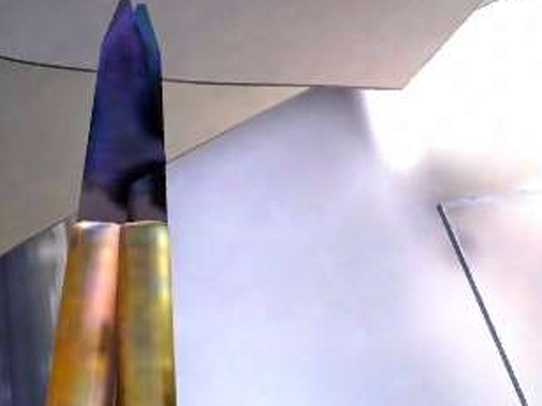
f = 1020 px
Seen from the camera, the spot at pixel (421, 41) lies at a depth of 11.5 inches.
Measured in 3D, the distance from the spot at pixel (251, 36) to the orange snips located at (122, 336) is 7.6 inches.
Looking through the camera, the orange snips located at (122, 336) is about 4.3 inches away.
